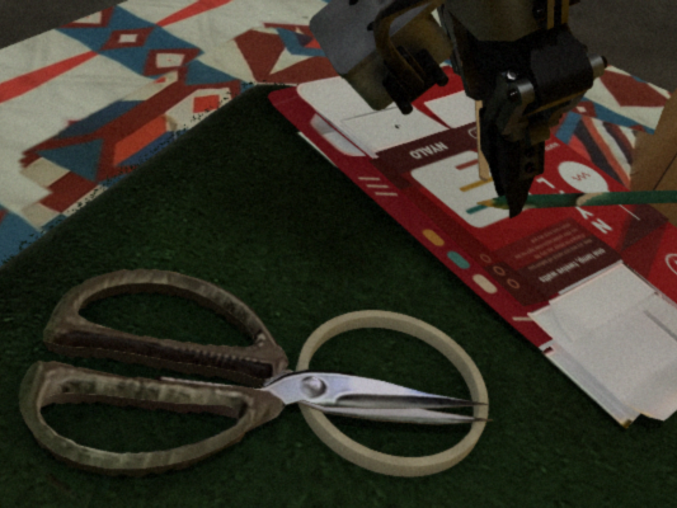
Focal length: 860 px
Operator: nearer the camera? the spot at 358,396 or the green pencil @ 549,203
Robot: spot at 358,396
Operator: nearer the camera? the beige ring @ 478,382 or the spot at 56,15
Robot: beige ring @ 478,382
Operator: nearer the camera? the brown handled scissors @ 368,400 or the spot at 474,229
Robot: brown handled scissors @ 368,400
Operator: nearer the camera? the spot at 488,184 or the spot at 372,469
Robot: spot at 372,469
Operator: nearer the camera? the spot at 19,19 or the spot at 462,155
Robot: spot at 462,155
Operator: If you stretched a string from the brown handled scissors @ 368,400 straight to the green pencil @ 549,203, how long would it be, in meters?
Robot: 0.157
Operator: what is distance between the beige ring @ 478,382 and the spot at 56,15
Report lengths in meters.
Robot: 0.946
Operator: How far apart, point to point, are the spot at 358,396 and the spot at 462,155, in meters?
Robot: 0.209
